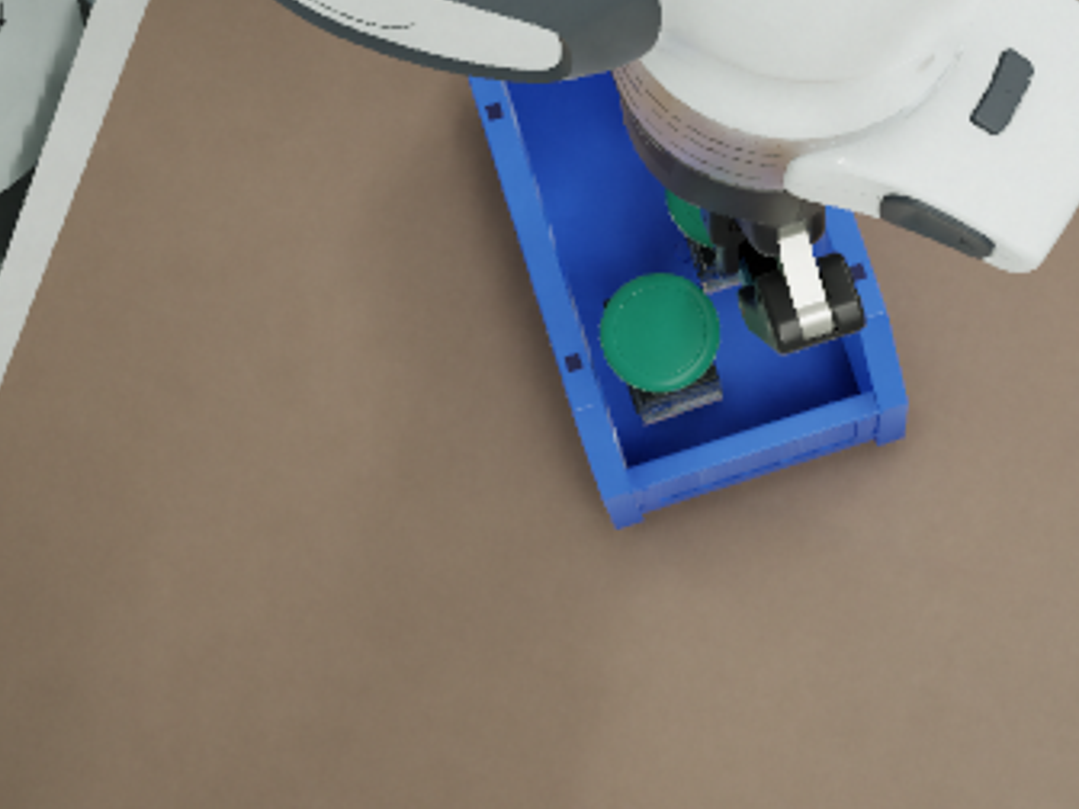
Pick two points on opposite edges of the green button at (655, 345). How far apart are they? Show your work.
Real span ≈ 3.9 cm
Endpoints: (607, 363), (719, 323)
Span in the image = sqrt((719 - 607)^2 + (363 - 323)^2) = 119 px
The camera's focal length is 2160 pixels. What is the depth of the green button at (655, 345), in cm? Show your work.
Depth = focal length * real span / span in the image = 2160 * 3.9 / 119 = 70.8 cm
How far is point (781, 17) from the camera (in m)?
0.42
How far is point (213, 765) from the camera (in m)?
0.78
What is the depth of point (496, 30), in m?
0.44
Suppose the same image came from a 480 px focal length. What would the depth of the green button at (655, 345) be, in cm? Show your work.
Depth = focal length * real span / span in the image = 480 * 3.9 / 119 = 15.7 cm
